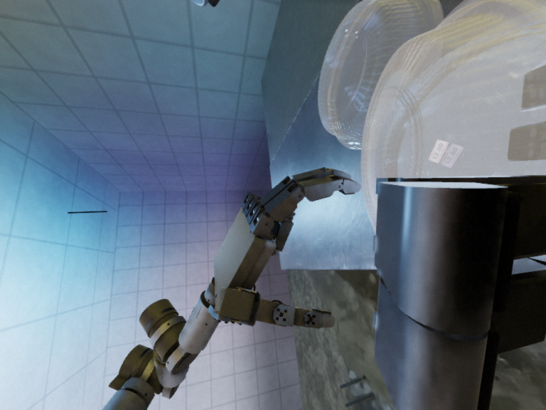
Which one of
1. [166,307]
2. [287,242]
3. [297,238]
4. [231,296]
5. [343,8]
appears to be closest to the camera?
[231,296]

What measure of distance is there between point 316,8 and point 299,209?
22.64 inches

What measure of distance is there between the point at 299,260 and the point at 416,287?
0.734 metres

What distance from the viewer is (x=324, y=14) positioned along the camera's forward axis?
1.794ft

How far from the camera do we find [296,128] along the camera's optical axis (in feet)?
2.405

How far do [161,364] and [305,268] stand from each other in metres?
0.442

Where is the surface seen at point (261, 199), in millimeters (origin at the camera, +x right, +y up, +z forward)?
(-16, 8, 316)

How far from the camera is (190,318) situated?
355mm

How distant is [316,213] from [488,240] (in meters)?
0.593

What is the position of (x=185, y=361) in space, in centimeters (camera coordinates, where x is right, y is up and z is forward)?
(-15.2, -27.1, 37.0)

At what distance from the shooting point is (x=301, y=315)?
0.936 ft

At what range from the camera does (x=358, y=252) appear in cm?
44.0

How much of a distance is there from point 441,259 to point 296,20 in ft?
3.037

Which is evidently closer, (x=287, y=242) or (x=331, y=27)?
(x=331, y=27)

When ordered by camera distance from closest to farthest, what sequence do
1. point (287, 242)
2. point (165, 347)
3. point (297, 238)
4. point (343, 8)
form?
point (165, 347), point (343, 8), point (297, 238), point (287, 242)

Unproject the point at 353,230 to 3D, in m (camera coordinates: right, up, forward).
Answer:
(0.171, -0.054, 0.454)

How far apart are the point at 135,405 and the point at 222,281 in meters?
0.386

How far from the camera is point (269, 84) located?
1065 mm

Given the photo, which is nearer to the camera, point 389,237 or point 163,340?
point 389,237

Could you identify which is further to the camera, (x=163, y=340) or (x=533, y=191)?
(x=163, y=340)

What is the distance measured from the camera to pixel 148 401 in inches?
18.58

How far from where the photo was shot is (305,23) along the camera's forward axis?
2.147 feet

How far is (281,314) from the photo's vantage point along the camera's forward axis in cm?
27.2
